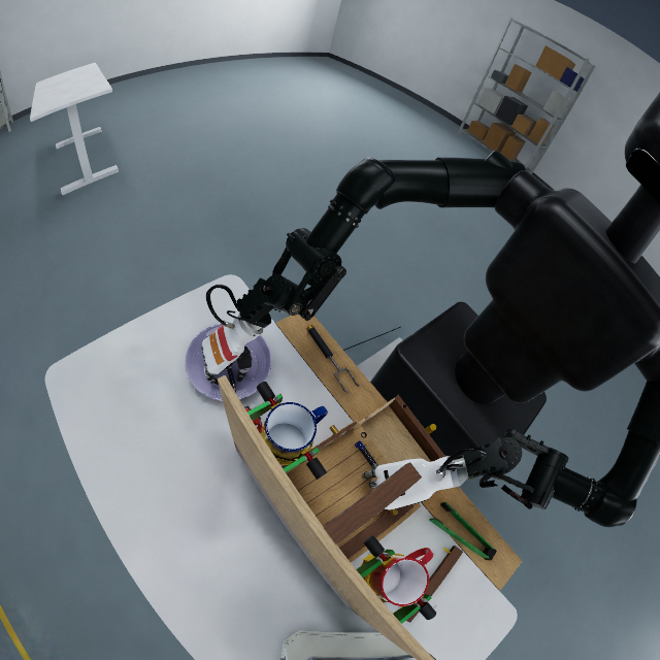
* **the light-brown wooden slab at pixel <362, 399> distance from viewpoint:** 784 mm
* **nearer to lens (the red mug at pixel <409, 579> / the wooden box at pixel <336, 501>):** The red mug
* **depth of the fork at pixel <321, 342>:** 823 mm
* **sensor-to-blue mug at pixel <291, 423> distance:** 535 mm
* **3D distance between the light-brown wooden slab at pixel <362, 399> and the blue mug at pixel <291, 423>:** 285 mm
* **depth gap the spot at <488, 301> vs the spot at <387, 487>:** 1792 mm
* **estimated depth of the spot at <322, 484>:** 612 mm
